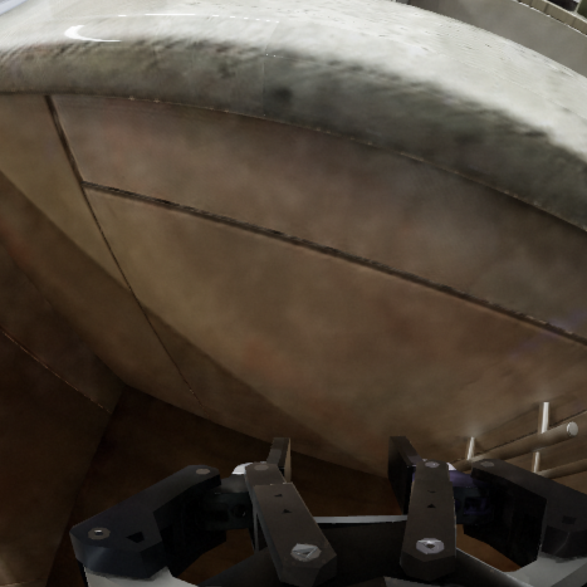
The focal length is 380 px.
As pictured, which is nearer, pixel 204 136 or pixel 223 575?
pixel 223 575

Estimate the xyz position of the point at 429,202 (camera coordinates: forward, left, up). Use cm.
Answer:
(14.3, -5.5, 3.7)

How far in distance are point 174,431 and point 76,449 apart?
0.866 ft

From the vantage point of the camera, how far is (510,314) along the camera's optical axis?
0.177 m

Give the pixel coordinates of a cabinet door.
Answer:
(324, 331)

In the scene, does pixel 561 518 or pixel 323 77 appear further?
pixel 323 77

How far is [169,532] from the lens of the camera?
0.088 meters

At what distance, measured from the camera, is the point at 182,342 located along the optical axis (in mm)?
382

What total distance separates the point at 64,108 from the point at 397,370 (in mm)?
278

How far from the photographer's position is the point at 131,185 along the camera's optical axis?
19.8 cm

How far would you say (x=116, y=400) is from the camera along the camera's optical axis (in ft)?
2.445

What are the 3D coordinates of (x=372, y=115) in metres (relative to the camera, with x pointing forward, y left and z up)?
(0.103, -0.023, 0.054)

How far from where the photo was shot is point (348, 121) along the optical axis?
108 millimetres

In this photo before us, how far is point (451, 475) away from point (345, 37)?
5.79 inches

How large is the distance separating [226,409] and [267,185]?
48.8 centimetres

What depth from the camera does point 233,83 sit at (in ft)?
0.357

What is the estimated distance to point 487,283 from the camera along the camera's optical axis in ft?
0.548

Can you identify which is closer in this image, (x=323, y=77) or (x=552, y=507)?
(x=552, y=507)
